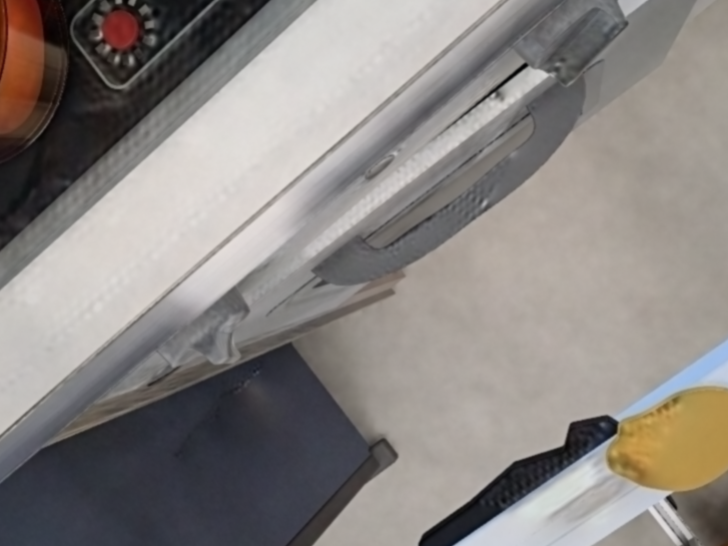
how far apart the surface at (458, 206) and the surface at (685, 504)
Report lengths in cm. Answer in JSON.
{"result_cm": 64.4}
need distance the surface at (20, 177) to the surface at (603, 243)
Report lengths in cm. Answer in JSON.
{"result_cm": 71.6}
In this image, is the surface at (261, 118) over 16 centimeters away from the camera? Answer in JSON.
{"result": true}
What's farther from the viewpoint: the surface at (638, 338) or the surface at (20, 177)? Answer in JSON.
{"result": "surface at (638, 338)"}
I want to know how far the surface at (603, 243) is from the camera. Report lengths in cm. Answer in JSON.
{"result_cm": 89.6}
Given the surface at (458, 206) and the surface at (281, 384), return the one closer to the camera. Answer in JSON.
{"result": "surface at (458, 206)"}
The surface at (685, 504): more than 200 centimeters from the lens or not? Answer in JSON.
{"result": false}
